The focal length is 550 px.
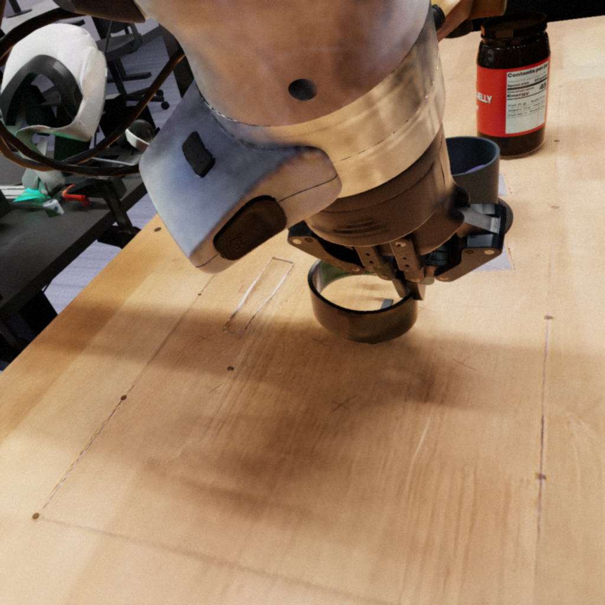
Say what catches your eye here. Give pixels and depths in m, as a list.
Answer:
- dark jar (513, 125): 0.565 m
- wide ring (400, 311): 0.375 m

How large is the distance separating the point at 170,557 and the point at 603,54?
0.830 metres

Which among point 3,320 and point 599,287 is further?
point 3,320

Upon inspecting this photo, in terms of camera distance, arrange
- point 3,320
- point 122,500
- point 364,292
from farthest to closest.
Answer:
point 3,320 → point 364,292 → point 122,500

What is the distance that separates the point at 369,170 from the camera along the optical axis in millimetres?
201

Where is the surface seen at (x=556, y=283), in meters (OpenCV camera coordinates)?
(0.198, -0.015, 0.426)

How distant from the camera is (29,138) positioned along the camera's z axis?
765mm

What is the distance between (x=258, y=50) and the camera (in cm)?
15.4

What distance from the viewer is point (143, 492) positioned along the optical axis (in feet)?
1.172

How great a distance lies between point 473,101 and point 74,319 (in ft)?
1.868

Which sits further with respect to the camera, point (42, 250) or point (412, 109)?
point (42, 250)

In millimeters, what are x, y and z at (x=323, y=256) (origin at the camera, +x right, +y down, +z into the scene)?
(13, -29, 343)

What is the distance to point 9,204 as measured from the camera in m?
0.825

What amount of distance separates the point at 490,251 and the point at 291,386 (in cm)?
18.0

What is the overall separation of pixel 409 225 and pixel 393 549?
6.82 inches

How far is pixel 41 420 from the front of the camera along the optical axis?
430 millimetres

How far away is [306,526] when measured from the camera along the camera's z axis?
31.4cm

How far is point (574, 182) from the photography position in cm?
53.0
